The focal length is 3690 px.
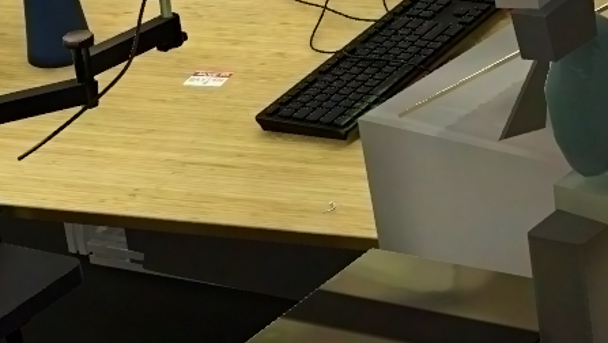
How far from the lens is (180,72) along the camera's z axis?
449.8 cm

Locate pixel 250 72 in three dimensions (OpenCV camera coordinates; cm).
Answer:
(-6.4, -11.9, 446.5)

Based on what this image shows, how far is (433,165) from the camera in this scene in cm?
350.2

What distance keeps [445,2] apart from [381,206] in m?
0.970

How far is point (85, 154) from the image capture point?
4.321 metres

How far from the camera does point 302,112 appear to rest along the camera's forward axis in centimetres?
427.4

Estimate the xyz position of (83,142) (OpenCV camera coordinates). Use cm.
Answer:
(-26.0, -3.4, 435.4)

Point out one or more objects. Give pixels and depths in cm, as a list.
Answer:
- black keyboard (414, 33): 443.5 cm

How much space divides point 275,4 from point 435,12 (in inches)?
10.00

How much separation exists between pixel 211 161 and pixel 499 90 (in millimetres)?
746

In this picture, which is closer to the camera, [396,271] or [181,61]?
[396,271]

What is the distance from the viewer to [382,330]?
341.0cm

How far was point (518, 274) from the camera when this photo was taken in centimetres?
349.3

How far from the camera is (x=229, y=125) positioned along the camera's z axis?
14.213ft

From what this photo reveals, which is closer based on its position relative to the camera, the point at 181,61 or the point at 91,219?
the point at 91,219

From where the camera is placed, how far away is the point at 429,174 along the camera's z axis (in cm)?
351.1

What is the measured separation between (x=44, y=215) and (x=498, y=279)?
885 mm

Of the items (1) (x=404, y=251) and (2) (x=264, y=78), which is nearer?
(1) (x=404, y=251)
